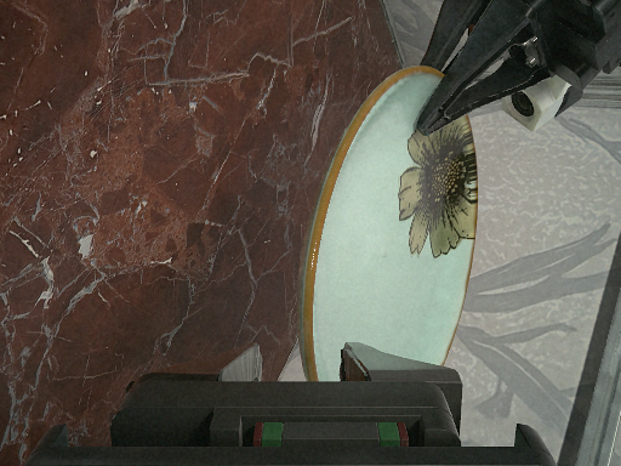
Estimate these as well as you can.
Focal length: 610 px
* **depth separation the point at (308, 341) to the point at (81, 104):** 24.6 cm
* **range to the point at (412, 452):** 11.5 cm
* **depth reading for the point at (166, 73):** 56.5 cm
* **deeper object, the point at (188, 84) vs the point at (409, 450):** The point at (188, 84)
* **the point at (121, 114) z distance from camera:** 53.0 cm
